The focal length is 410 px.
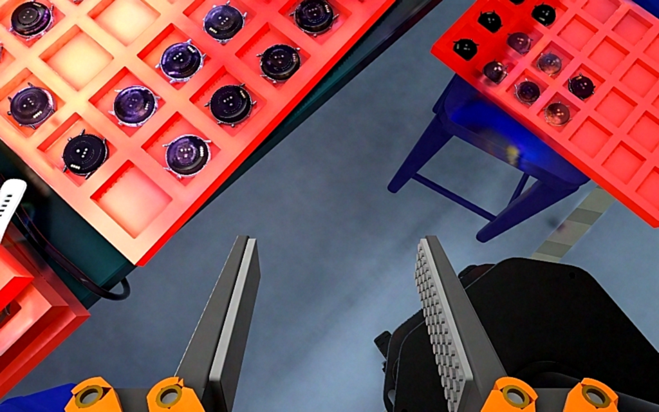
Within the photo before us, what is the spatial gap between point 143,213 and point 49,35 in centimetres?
22.2

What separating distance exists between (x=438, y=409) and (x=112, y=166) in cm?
65.3

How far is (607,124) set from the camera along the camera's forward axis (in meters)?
0.708

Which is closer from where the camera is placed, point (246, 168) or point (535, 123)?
point (246, 168)

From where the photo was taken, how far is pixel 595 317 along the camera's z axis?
75.5 centimetres

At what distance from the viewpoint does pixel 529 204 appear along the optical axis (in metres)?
0.852

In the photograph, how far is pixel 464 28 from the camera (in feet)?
2.506

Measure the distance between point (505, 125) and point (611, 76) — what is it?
207 millimetres

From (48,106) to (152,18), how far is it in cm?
14.4

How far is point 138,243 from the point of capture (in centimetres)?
38.5

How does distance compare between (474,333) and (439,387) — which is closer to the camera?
(474,333)

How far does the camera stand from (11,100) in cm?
41.6

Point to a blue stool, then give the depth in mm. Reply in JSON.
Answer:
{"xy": [462, 114], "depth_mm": 738}

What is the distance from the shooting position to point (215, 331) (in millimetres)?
119

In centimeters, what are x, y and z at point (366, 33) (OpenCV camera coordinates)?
(4.2, -19.4, 45.8)

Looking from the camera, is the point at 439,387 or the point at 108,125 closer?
the point at 108,125

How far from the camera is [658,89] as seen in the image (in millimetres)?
723

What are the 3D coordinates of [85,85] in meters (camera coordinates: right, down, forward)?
(-0.251, -0.124, 0.418)
